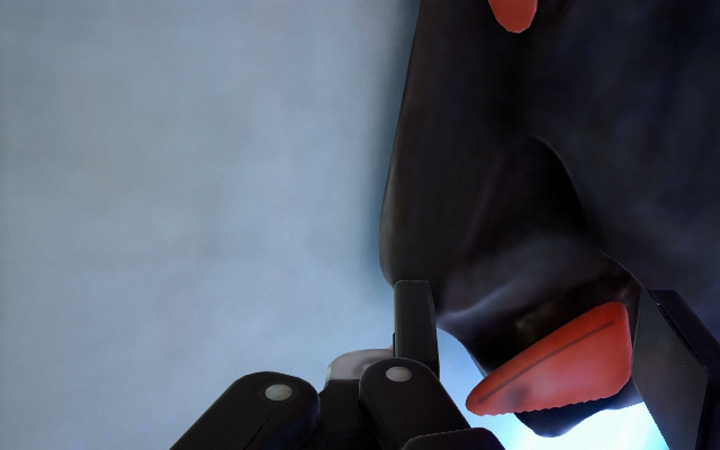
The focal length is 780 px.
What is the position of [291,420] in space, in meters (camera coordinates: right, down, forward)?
(-0.010, 0.028, 0.111)

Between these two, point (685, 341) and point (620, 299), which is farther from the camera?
point (620, 299)

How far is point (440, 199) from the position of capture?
0.213m

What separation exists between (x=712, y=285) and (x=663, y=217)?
0.129ft

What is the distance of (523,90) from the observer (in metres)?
0.209

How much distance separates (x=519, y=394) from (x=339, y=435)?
0.122m

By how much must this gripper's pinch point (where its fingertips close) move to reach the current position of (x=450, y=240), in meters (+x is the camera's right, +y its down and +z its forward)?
(-0.012, -0.017, 0.045)

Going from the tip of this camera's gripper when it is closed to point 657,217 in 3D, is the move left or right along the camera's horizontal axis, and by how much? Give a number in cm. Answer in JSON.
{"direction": "right", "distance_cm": 4.2}

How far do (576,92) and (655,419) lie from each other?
0.294 ft

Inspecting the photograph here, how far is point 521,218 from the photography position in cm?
22.6

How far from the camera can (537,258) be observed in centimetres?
22.1

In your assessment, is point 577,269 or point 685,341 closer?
point 685,341

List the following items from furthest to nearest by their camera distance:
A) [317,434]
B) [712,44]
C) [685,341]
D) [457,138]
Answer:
1. [457,138]
2. [712,44]
3. [685,341]
4. [317,434]

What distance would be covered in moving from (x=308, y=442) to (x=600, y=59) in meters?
0.132

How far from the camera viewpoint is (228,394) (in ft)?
0.379

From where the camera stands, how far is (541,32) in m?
0.199

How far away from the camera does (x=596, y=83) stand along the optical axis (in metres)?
0.202

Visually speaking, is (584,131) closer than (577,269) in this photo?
Yes

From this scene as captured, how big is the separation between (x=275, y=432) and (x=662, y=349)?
0.080m

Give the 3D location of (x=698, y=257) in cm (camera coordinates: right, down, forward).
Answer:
(9.3, 0.9, 21.6)

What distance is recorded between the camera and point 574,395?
9.21 inches

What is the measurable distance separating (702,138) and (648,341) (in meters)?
0.065

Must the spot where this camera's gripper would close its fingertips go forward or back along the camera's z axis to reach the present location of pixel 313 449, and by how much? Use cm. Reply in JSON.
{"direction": "back", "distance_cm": 5.4}

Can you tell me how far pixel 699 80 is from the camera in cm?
19.4

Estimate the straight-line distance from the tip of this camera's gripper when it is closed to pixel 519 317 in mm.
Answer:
67

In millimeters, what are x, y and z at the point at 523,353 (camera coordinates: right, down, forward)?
(46, 36, 221)

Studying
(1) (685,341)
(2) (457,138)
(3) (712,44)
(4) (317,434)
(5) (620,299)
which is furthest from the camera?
(5) (620,299)
